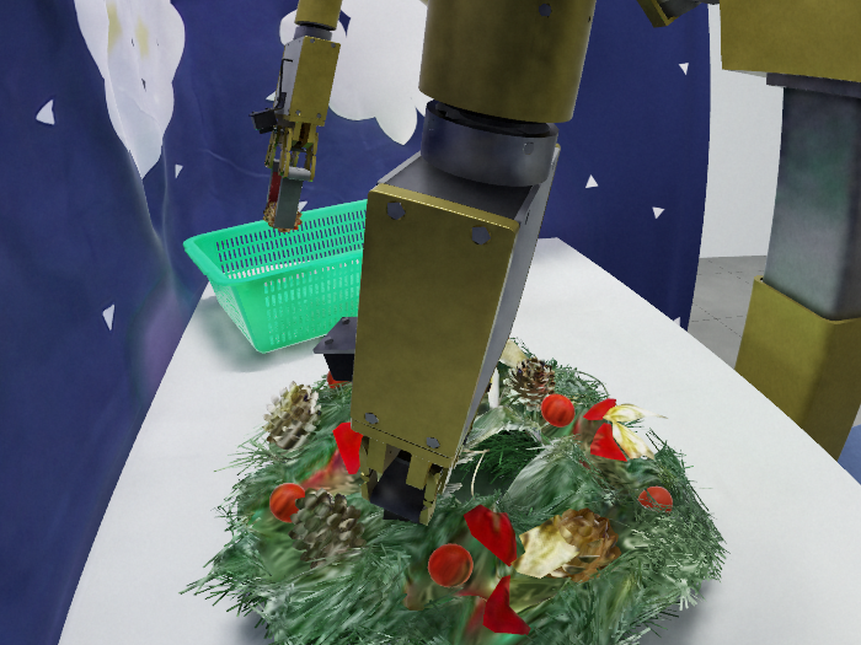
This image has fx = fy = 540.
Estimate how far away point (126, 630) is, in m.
0.280
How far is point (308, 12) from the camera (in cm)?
50.2
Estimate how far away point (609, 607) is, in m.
0.209
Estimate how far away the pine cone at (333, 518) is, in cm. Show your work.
Actual size ≈ 3.6 cm
Endpoints: (292, 528), (360, 513)
Apparent size = sqrt((360 - 292)^2 + (528 - 513)^2) = 70 px
Distance from the camera = focal length * actual size / apparent size = 540 * 3.6 / 70 = 27.8 cm
